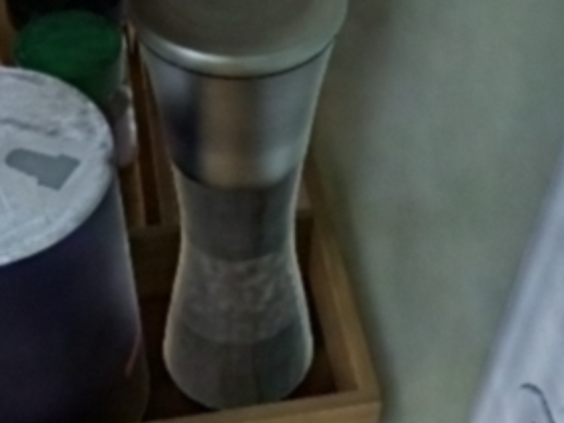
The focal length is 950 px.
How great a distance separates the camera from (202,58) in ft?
0.846

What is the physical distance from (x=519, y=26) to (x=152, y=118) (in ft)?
0.926

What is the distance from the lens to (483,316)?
24.4 cm

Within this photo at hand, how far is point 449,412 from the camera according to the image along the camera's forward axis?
0.285 meters

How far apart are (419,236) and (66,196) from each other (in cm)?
10.9

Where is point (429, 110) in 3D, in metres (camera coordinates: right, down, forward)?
(0.043, -0.029, 0.273)

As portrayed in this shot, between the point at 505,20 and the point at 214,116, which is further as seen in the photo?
the point at 214,116

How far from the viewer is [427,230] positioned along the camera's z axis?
28.8 centimetres

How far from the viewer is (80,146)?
11.92 inches

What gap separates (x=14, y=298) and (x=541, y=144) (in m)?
0.167

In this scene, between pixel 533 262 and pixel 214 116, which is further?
pixel 214 116

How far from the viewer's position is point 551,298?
0.603 feet

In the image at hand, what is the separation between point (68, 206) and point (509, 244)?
0.441ft

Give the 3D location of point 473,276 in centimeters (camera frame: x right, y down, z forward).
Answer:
(5.1, 1.7, 24.8)

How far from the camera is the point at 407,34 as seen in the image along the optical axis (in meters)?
0.288

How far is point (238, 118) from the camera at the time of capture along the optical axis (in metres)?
0.279
